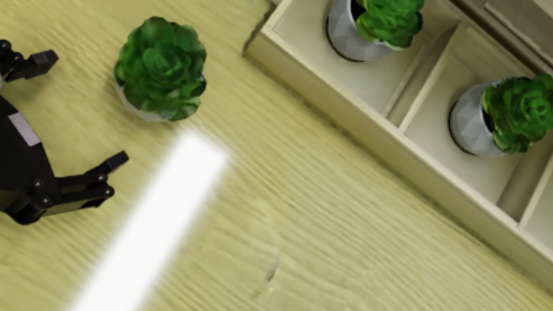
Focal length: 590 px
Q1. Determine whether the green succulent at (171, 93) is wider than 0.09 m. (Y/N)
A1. N

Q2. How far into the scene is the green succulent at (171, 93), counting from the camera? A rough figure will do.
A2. 0.39 m

